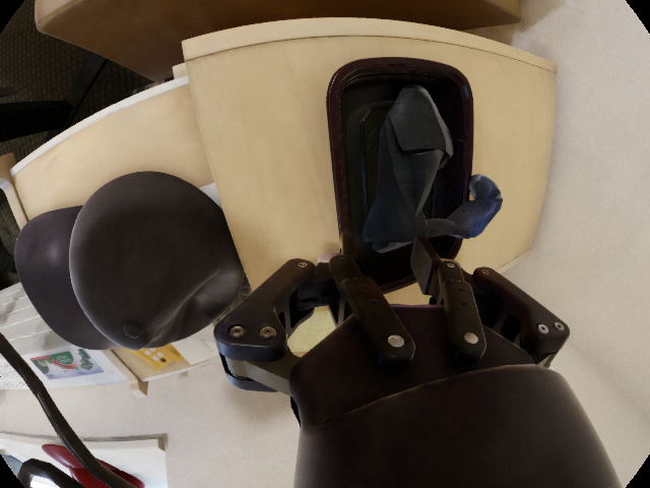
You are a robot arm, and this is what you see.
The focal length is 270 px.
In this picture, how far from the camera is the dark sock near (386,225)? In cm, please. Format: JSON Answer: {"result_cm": 24.0}
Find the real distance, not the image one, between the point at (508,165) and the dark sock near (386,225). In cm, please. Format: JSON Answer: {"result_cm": 24.7}
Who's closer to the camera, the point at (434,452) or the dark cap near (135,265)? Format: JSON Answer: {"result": "point at (434,452)"}
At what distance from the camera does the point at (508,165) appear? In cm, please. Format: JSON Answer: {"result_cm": 31.5}
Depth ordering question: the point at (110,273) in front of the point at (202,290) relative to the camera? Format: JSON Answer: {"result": true}
